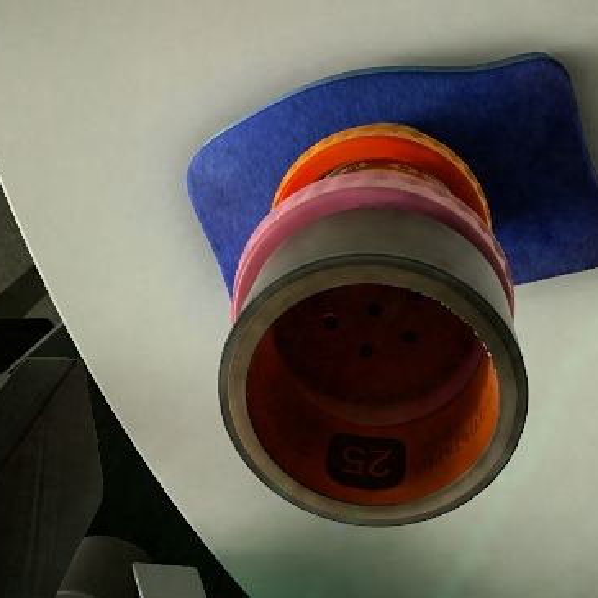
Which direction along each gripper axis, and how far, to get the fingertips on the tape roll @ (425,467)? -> Right: 0.6 cm / down: 2.1 cm / forward: 1.3 cm
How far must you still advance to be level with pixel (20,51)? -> 14.3 cm
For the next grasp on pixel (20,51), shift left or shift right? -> Left
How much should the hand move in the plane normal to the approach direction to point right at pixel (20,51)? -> Left: 10.4 cm / up: 3.0 cm
